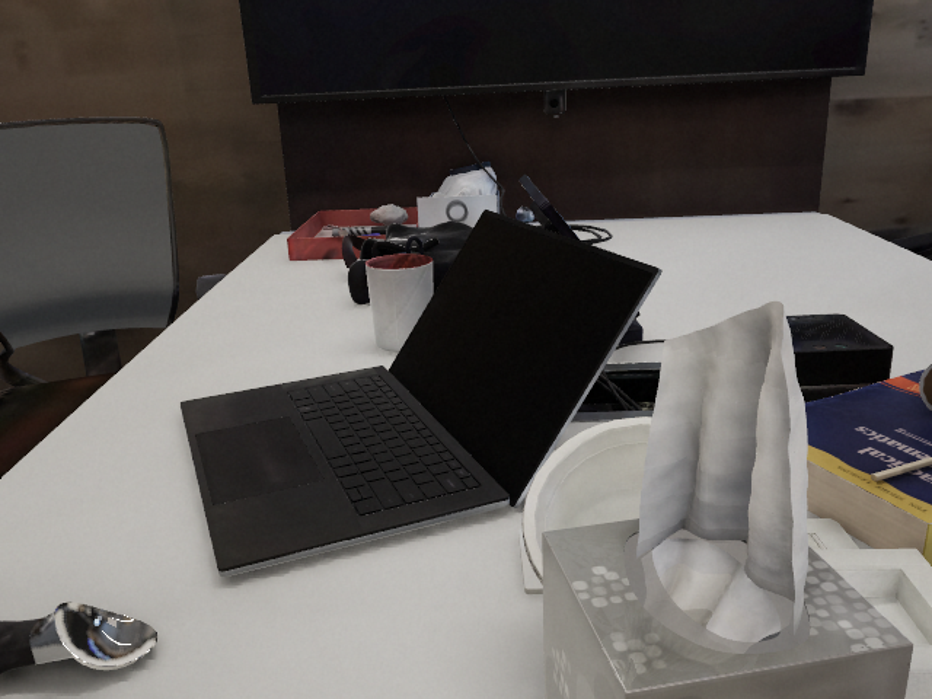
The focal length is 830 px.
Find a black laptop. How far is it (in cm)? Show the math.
Location: (291, 482)
Edges: (211, 542), (648, 265)
Size in the image = sqrt((648 - 211)^2 + (542 - 265)^2) = 517 px
Real size: about 40.3 cm
Depth = focal length * real size / size in the image = 830 * 40.3 / 517 = 64.7 cm
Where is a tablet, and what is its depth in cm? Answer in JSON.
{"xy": [540, 204], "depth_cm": 93.5}
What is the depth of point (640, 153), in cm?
179.6
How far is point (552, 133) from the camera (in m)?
1.785
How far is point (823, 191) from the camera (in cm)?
209.5
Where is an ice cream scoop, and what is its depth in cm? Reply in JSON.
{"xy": [96, 628], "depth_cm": 51.9}
